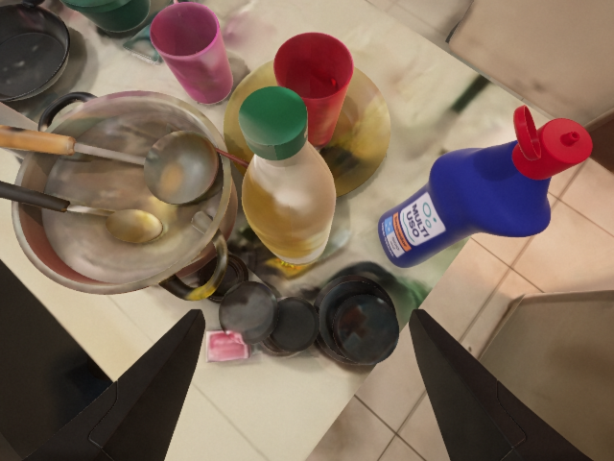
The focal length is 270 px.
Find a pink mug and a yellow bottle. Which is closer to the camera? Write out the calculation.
Pink mug: at (207, 83), depth ≈ 36.9 cm
Yellow bottle: at (281, 206), depth ≈ 16.9 cm
Depths: 16.9 < 36.9
Closer: yellow bottle
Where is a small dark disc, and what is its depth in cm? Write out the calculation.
Pixel: (253, 303)
Endpoints: (248, 281), (248, 344)
Apparent span = 344 - 281 = 63 px
Real span ≈ 7.3 cm
Distance from the camera = focal length × real span / apparent span = 270 × 7.3 / 63 = 31.3 cm
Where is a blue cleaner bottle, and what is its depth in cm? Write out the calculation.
Pixel: (461, 180)
Endpoints: (458, 149), (514, 237)
Apparent span = √((514 - 458)² + (237 - 149)²) = 104 px
Real span ≈ 7.6 cm
Distance from the camera = focal length × real span / apparent span = 270 × 7.6 / 104 = 19.7 cm
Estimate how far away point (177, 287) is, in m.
0.27
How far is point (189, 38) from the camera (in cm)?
38.3
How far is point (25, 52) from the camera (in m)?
0.43
